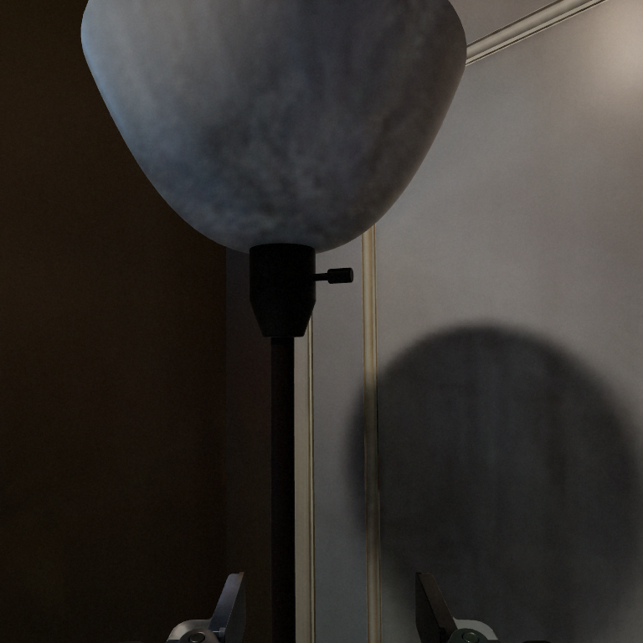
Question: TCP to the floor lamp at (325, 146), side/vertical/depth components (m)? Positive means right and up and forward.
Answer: (-0.002, 0.206, 0.044)

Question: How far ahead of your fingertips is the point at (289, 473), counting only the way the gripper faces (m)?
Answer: 0.108

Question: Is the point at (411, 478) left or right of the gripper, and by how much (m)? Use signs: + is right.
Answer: 0.116

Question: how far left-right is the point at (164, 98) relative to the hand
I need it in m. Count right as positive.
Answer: -0.085

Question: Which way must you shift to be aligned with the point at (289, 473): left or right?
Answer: left

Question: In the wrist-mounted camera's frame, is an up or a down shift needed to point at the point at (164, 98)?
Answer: up

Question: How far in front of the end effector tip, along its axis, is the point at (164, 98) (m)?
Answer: 0.039

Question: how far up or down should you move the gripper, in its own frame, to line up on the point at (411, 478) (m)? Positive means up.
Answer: -0.087

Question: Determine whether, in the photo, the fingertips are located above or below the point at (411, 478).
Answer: below

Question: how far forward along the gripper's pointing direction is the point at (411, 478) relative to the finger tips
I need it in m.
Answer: 0.415

